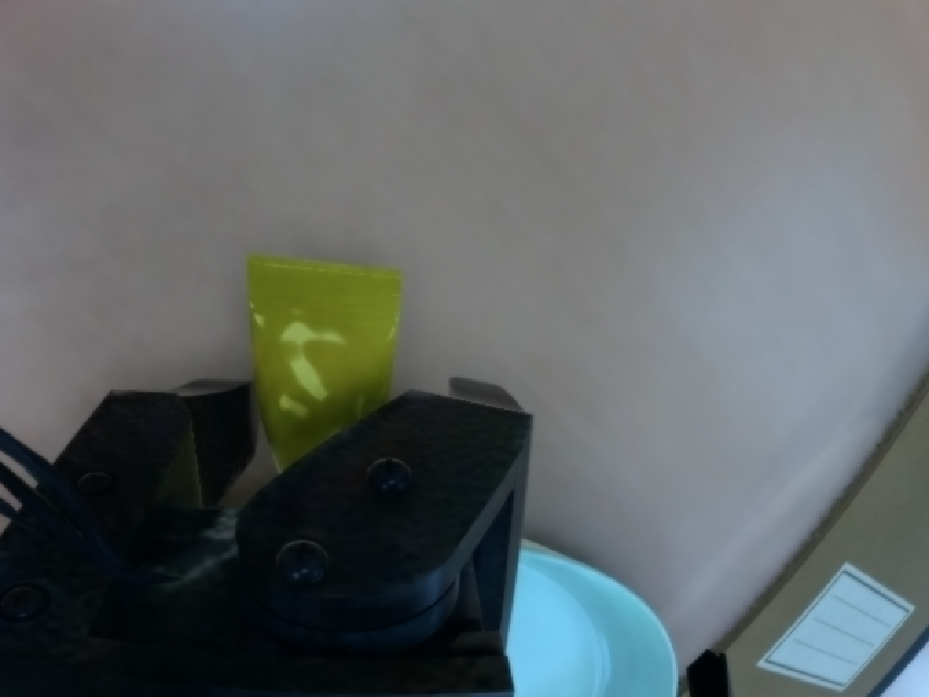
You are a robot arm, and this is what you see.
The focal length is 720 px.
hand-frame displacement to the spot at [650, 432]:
right by 6.6 centimetres, then down by 3.3 centimetres, then forward by 4.4 centimetres
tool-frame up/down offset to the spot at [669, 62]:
up by 5.0 centimetres
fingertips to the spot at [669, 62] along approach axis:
4.3 centimetres
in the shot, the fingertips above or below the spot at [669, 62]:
below
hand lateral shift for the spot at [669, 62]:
right by 6.1 centimetres
